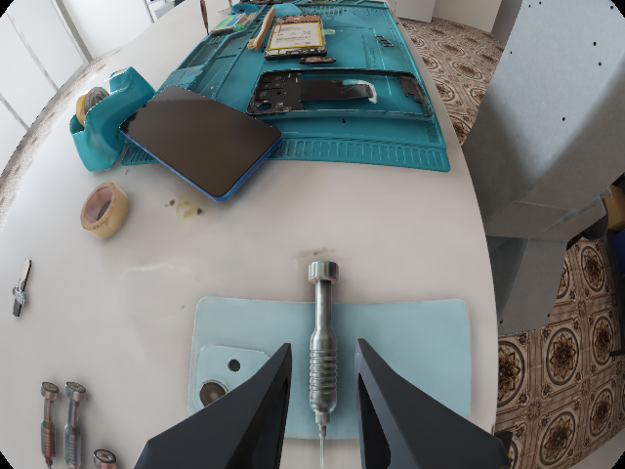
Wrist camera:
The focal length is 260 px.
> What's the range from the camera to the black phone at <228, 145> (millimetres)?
183 mm.
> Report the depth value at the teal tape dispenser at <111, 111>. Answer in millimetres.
189 mm.
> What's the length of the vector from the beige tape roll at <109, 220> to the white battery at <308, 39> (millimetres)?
296 mm.
